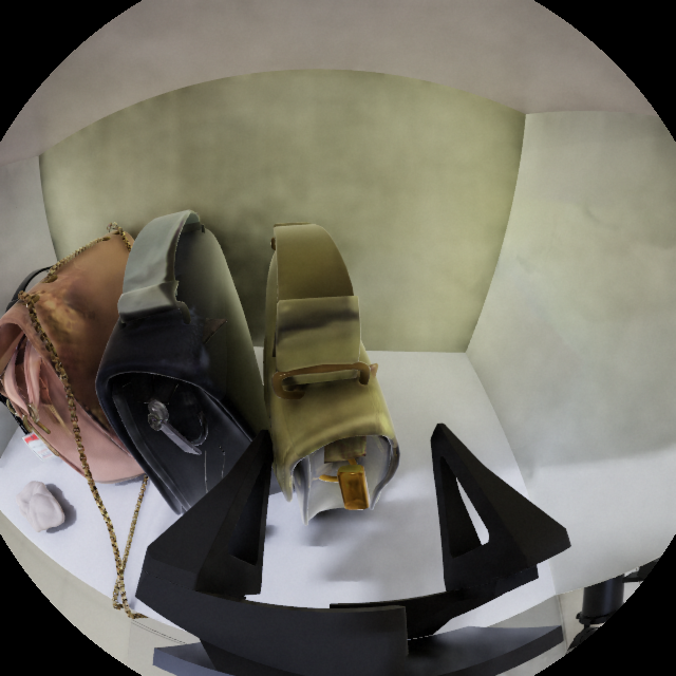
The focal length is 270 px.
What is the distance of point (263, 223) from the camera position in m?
0.24

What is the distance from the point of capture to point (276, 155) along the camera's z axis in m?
0.20

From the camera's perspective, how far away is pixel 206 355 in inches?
3.74

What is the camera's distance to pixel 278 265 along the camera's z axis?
0.320 feet

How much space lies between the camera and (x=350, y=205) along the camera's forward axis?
237mm

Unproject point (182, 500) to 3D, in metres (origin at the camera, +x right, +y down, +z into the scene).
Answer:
(-0.102, 0.106, 0.133)

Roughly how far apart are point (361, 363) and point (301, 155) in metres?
0.22

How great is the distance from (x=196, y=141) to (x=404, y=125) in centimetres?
19.8

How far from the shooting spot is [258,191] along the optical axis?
8.87 inches

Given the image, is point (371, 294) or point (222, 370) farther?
point (371, 294)

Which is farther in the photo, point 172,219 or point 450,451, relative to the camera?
point 172,219

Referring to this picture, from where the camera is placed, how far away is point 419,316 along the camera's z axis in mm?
313

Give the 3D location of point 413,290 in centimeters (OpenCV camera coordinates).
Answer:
(8.5, -5.3, 29.3)

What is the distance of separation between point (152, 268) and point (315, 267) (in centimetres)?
7.6

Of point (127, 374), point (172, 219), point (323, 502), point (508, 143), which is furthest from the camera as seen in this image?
point (508, 143)

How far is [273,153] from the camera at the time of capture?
0.20 meters

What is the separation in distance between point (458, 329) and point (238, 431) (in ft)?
0.97
